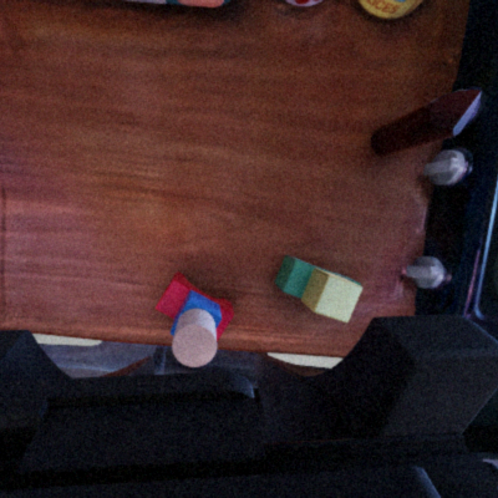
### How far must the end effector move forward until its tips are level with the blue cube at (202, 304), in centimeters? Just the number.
5.5

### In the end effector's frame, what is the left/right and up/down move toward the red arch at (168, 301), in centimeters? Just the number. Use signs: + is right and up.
(-2.9, -1.8)

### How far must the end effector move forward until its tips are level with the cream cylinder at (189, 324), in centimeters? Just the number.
2.2

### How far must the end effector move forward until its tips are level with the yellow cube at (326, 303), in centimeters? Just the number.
4.9

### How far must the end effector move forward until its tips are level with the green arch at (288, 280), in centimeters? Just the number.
8.0

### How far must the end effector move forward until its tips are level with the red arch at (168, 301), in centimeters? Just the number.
7.5

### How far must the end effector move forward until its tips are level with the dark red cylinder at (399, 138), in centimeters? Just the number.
11.4

